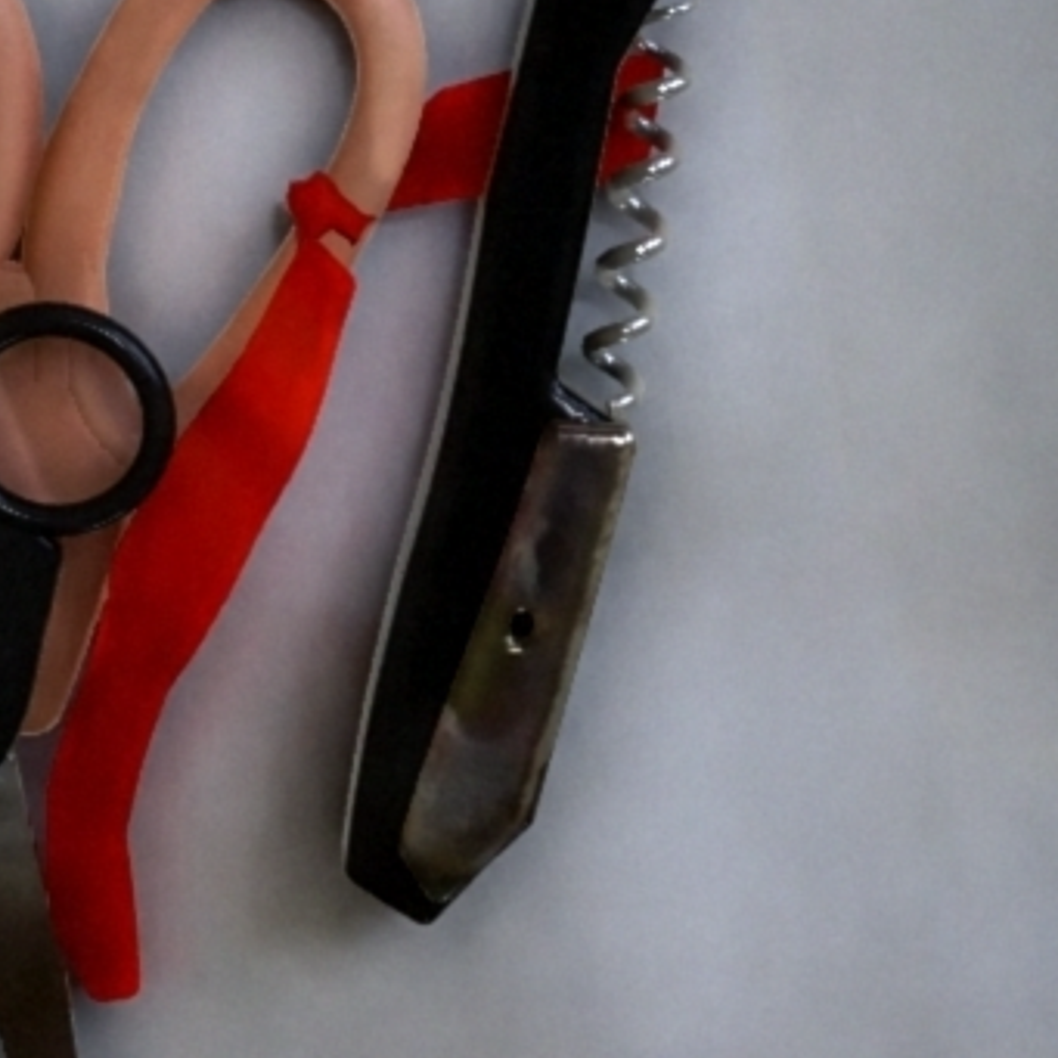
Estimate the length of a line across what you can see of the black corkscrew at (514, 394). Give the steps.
True span ≈ 2.3 cm
Opposite edges: (444, 379), (626, 420)
Apparent span = sqrt((626 - 444)^2 + (420 - 379)^2) = 187 px
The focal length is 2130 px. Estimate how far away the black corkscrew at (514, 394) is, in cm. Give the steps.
Depth = focal length * true span / apparent span = 2130 * 2.3 / 187 = 26.2 cm
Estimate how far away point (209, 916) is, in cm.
28.8
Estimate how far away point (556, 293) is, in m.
0.252
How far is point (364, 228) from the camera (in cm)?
25.3
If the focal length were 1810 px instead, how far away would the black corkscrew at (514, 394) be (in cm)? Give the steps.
Depth = focal length * true span / apparent span = 1810 * 2.3 / 187 = 22.3 cm
